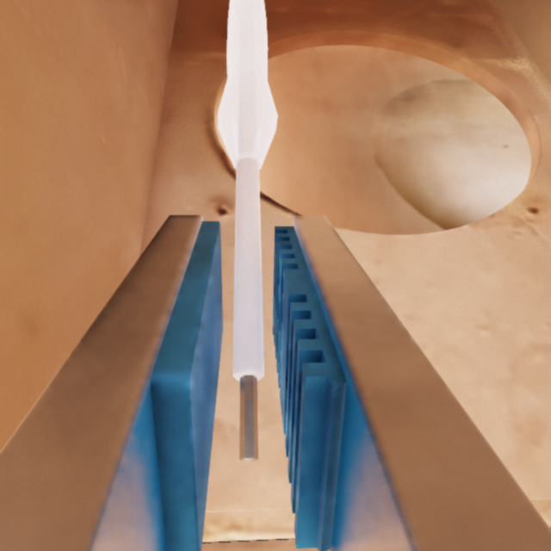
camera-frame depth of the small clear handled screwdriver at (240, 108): Around 97 millimetres
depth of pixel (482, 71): Around 173 millimetres
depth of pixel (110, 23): Around 95 millimetres
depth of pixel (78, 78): Around 77 millimetres
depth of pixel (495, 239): Around 123 millimetres
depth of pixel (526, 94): Around 163 millimetres
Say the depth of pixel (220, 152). Around 139 millimetres
